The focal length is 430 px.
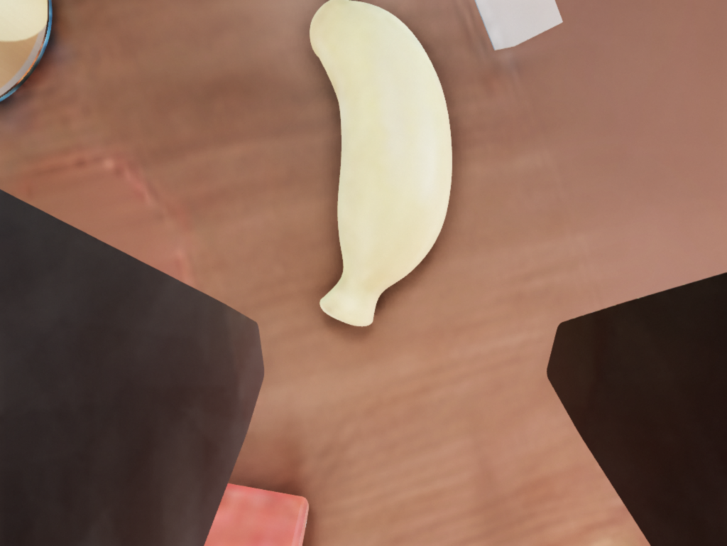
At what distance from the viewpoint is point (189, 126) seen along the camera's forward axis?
137 mm

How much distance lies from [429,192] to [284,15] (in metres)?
0.079

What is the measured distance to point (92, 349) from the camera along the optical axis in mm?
31

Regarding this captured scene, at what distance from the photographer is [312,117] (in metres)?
0.137

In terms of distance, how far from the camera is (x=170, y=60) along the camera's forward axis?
0.451 ft

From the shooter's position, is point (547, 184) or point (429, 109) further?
point (547, 184)

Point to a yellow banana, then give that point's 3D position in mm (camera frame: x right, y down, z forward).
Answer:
(392, 239), at (8, -9, 113)

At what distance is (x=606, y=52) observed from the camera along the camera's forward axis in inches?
5.42

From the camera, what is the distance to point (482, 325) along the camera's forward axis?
135mm

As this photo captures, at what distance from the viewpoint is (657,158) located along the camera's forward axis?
137mm

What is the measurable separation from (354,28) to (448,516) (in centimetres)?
14.7

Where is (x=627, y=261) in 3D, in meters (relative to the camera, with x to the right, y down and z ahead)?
(0.084, -0.004, 0.136)

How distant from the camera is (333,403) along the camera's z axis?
13.4cm

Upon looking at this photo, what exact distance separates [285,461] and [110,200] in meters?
0.100

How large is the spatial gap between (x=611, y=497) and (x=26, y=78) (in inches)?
8.96

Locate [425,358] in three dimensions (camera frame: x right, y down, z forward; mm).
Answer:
(20, 27, 135)

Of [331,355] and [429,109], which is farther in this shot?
[331,355]

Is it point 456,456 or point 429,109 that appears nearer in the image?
point 429,109
